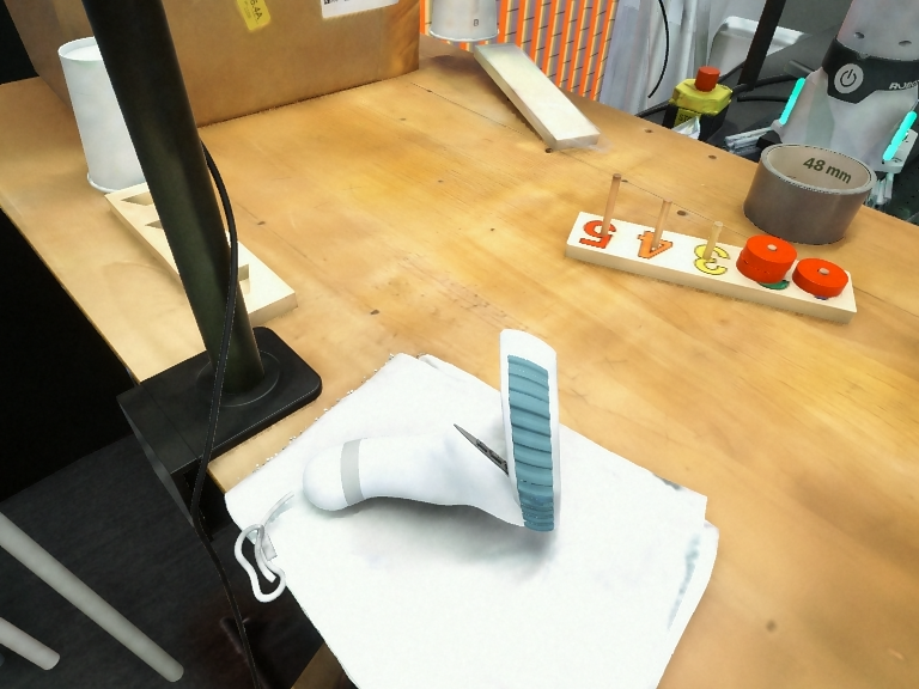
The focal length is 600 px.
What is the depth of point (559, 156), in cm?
62.3
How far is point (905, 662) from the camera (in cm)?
27.3
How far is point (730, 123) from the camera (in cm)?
102.6
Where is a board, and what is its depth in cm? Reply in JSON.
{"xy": [574, 126], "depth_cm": 63.4}
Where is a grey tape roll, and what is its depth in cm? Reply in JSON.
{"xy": [827, 207], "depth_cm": 49.4}
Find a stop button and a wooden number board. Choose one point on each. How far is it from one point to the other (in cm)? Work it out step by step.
Stop button: pixel (700, 104), depth: about 94.0 cm
Wooden number board: pixel (693, 257), depth: about 47.6 cm
Difference in the image plane: about 36.0 cm
Depth difference = 94.0 - 47.6 = 46.4 cm
Total distance = sqrt(difference in the image plane^2 + depth difference^2) = sqrt(36.0^2 + 46.4^2) = 58.7 cm
